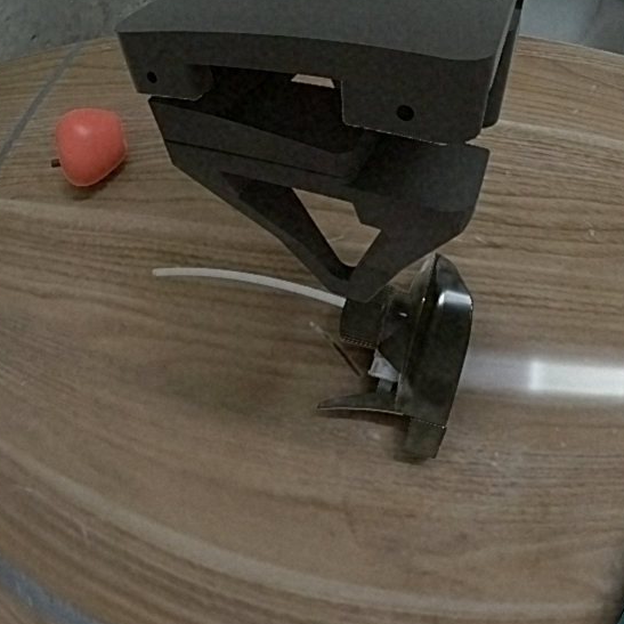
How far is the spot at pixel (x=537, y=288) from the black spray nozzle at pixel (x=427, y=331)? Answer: 7.4 cm.
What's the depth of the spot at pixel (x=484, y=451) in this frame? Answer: 18.8 cm.
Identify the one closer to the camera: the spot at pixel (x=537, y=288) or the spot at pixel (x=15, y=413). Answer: The spot at pixel (x=537, y=288).
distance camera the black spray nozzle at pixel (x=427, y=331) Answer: 18.5 cm.
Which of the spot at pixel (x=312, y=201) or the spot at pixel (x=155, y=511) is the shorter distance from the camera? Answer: The spot at pixel (x=155, y=511).
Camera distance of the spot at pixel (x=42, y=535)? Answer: 21.5 cm.
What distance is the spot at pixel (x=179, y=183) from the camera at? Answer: 27.8 cm.
